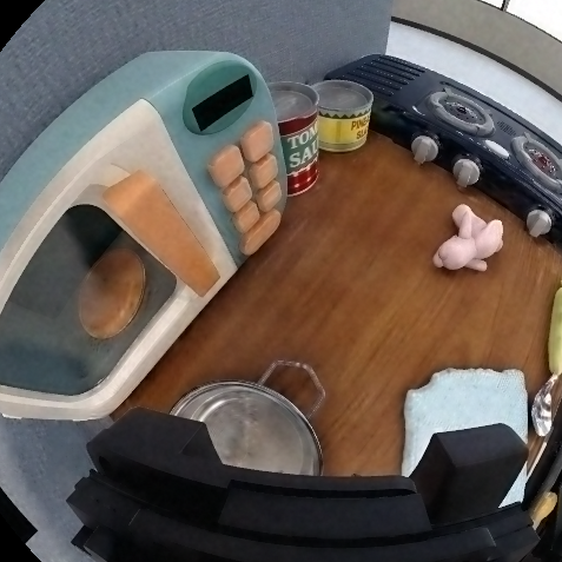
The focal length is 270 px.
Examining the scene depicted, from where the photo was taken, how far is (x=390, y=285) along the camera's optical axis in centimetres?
19.2

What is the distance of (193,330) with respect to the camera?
0.199 metres

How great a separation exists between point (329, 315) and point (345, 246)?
0.190 feet

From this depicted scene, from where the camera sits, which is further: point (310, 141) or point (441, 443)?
point (310, 141)

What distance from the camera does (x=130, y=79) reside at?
0.096m

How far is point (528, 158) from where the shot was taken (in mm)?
172

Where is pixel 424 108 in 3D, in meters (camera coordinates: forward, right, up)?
(0.222, 0.148, 0.188)

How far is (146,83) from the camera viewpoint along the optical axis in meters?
0.088

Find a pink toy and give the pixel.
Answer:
[450,253]

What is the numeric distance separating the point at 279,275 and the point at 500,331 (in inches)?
7.29

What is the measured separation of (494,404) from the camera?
136 millimetres

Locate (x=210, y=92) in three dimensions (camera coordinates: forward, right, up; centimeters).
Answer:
(9.0, -3.1, 7.6)

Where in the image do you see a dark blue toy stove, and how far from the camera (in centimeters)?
(412, 111), 21.7 centimeters

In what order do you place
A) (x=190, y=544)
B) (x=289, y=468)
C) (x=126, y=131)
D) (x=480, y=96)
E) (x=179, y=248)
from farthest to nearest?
1. (x=480, y=96)
2. (x=289, y=468)
3. (x=179, y=248)
4. (x=126, y=131)
5. (x=190, y=544)

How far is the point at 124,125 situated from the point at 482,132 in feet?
0.999

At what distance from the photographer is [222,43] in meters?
0.173

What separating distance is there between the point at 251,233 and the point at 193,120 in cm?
9.4

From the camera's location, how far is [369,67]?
266 millimetres

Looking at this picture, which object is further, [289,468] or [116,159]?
[289,468]
